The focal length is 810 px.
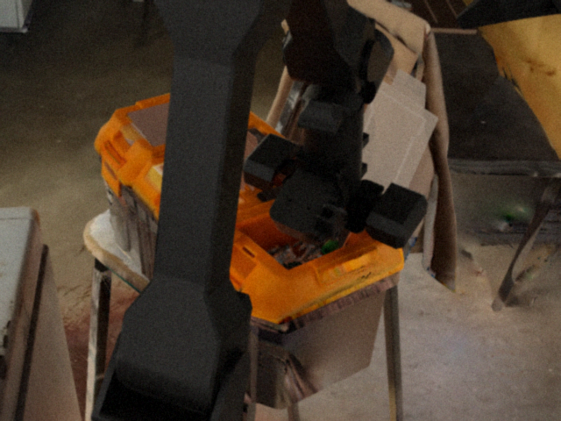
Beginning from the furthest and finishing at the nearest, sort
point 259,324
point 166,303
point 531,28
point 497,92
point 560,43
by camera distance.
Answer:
point 531,28
point 560,43
point 497,92
point 259,324
point 166,303

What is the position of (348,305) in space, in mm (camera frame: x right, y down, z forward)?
(71, 99, 839)

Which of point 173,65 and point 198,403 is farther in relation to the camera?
point 198,403

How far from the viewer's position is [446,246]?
46.94 inches

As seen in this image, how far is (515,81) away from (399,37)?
1.727 metres

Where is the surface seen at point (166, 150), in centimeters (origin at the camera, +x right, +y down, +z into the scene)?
(-6.7, -3.5, 47.7)

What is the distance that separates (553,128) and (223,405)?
2.172 metres

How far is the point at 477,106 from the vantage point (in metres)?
2.007

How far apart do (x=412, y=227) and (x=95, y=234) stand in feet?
1.783

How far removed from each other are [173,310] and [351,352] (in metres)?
0.449

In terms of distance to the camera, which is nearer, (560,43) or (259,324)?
(259,324)

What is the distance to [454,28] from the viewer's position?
2.429m

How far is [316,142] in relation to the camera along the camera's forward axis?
0.736 metres

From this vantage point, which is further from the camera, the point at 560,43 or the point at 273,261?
the point at 560,43

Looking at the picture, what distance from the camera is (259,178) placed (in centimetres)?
82.1

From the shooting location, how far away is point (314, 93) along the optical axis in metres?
0.715

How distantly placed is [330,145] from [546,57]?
6.404ft

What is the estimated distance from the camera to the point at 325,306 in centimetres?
81.8

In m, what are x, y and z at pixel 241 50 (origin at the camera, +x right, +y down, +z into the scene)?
(-0.022, -0.089, 0.447)

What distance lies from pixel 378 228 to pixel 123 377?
329 mm

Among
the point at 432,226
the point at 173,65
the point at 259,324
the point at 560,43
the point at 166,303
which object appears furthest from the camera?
the point at 560,43

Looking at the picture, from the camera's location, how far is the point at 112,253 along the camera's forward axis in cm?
111.7

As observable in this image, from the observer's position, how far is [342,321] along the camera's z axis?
864 millimetres
